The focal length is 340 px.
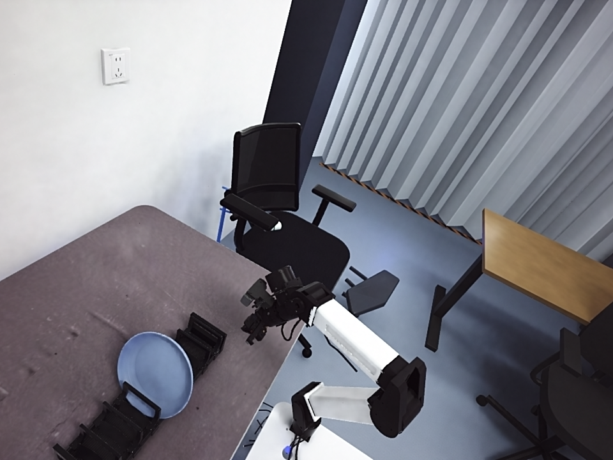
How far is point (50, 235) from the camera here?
1.013m

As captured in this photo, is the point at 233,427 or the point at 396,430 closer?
the point at 396,430

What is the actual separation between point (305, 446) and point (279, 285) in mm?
416

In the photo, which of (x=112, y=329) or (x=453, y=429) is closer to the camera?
(x=112, y=329)

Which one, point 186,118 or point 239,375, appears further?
point 186,118

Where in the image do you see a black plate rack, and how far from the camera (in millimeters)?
[118,440], 706 millimeters

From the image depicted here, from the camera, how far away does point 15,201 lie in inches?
33.86

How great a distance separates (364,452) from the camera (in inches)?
63.60

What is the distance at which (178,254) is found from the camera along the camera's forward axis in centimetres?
116.6

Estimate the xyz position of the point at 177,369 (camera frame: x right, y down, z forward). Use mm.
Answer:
(-296, 317, 763)

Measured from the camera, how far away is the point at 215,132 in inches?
63.97

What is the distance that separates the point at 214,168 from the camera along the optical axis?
1790 millimetres

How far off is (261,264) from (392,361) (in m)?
0.975

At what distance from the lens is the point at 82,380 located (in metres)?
0.780

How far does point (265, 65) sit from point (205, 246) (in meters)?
1.066

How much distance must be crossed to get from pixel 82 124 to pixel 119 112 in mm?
129

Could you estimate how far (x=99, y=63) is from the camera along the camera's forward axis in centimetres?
89.9

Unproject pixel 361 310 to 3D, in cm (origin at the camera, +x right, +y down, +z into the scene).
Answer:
(30.4, 45.4, 194.1)
